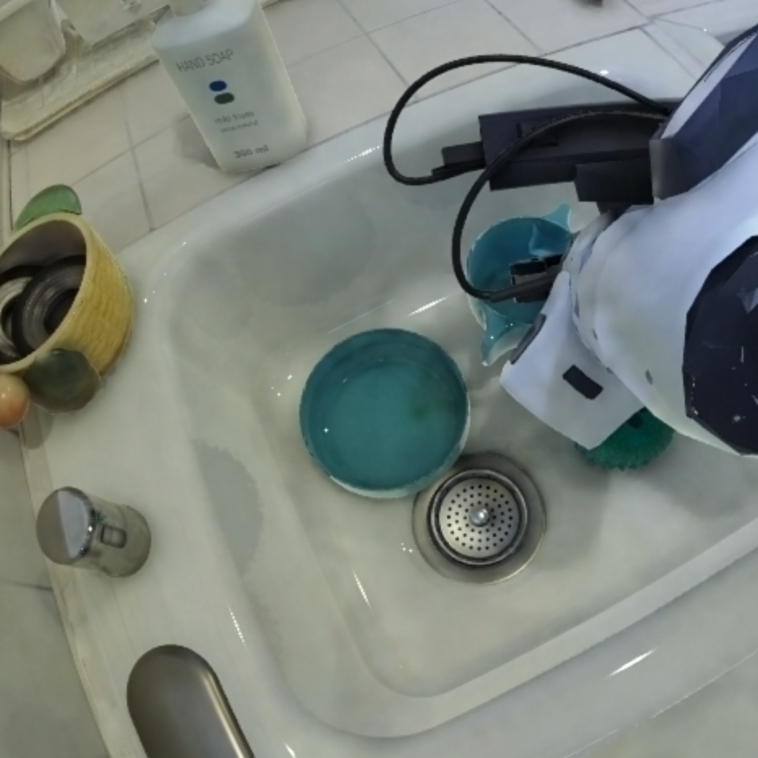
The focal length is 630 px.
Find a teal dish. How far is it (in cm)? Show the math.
Location: (418, 417)
Edges: (299, 413), (470, 413)
Span in pixels = 470 − 299 = 171 px
Real span ≈ 15.0 cm
Depth = focal length × real span / span in pixels = 630 × 15.0 / 171 = 55.3 cm
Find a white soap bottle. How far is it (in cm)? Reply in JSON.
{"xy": [244, 95], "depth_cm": 35.8}
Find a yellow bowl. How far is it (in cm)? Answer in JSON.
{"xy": [82, 350], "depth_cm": 34.0}
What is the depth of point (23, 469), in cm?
35.8
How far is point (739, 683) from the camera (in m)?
0.469
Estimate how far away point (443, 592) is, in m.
0.519
